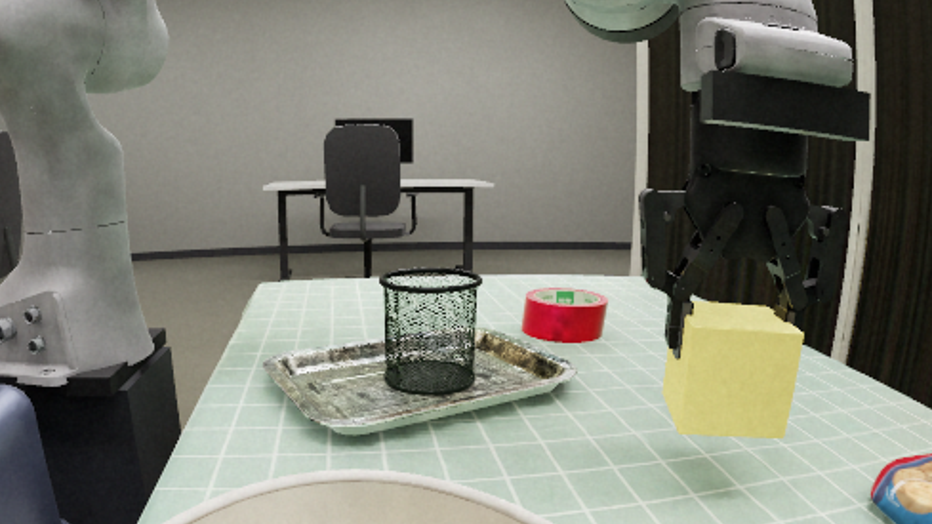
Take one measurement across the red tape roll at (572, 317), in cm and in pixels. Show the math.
True size ≈ 9.4 cm
Edge pixels: (524, 309), (603, 321)
Size in the image = √((603 − 524)² + (321 − 309)²) = 80 px
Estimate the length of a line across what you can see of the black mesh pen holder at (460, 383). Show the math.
True size ≈ 7.7 cm
Edge pixels: (384, 331), (474, 331)
Size in the image = 474 − 384 = 90 px
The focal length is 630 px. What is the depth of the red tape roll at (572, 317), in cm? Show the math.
Depth = focal length × true size ÷ size in the image = 630 × 9.4 ÷ 80 = 74.0 cm
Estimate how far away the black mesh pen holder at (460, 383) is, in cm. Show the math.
Depth = focal length × true size ÷ size in the image = 630 × 7.7 ÷ 90 = 53.9 cm
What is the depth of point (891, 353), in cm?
77.3
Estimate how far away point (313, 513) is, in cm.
10.4
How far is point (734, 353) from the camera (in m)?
0.330
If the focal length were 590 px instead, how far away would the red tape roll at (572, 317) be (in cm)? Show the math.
Depth = focal length × true size ÷ size in the image = 590 × 9.4 ÷ 80 = 69.3 cm
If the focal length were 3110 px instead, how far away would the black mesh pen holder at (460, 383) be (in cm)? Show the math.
Depth = focal length × true size ÷ size in the image = 3110 × 7.7 ÷ 90 = 266.1 cm
